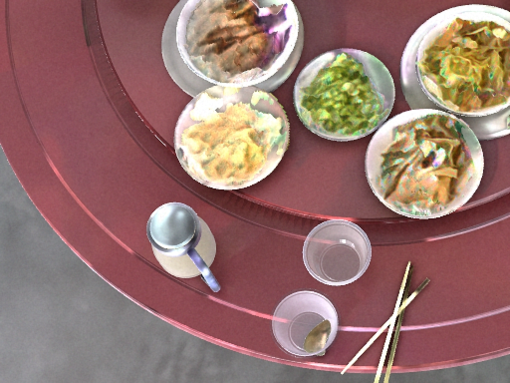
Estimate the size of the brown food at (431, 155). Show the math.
Real span: about 19.4 cm
Opposite edges: (402, 212), (451, 117)
Span in the image = sqrt((451 - 402)^2 + (212 - 117)^2) = 107 px
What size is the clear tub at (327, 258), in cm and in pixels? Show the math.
Real span: about 11.8 cm
Opposite edges: (302, 252), (371, 252)
Span in the image = 371 - 302 = 69 px
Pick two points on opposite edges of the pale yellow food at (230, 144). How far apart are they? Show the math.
Real span: about 16.1 cm
Opposite edges: (217, 182), (246, 102)
Span in the image = sqrt((246 - 217)^2 + (182 - 102)^2) = 85 px
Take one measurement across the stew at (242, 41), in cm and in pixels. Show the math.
Real span: about 20.4 cm
Opposite edges: (186, 41), (292, 41)
Span in the image = 292 - 186 = 106 px
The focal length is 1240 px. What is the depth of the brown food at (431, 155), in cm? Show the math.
Depth = focal length * real span / span in the image = 1240 * 19.4 / 107 = 224.8 cm
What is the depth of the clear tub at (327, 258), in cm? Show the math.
Depth = focal length * real span / span in the image = 1240 * 11.8 / 69 = 212.1 cm
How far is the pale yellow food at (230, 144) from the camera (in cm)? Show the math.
Depth = focal length * real span / span in the image = 1240 * 16.1 / 85 = 234.9 cm
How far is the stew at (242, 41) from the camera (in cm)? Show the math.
Depth = focal length * real span / span in the image = 1240 * 20.4 / 106 = 238.6 cm
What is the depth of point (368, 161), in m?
2.191
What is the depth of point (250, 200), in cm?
224.6
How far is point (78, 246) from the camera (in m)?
2.282
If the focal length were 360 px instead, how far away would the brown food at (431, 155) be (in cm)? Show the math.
Depth = focal length * real span / span in the image = 360 * 19.4 / 107 = 65.3 cm
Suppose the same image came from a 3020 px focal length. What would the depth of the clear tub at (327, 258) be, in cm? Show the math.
Depth = focal length * real span / span in the image = 3020 * 11.8 / 69 = 516.5 cm
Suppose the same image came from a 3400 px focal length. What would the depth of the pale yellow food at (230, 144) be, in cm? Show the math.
Depth = focal length * real span / span in the image = 3400 * 16.1 / 85 = 644.0 cm
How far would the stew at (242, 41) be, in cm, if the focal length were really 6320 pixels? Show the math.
Depth = focal length * real span / span in the image = 6320 * 20.4 / 106 = 1216.3 cm
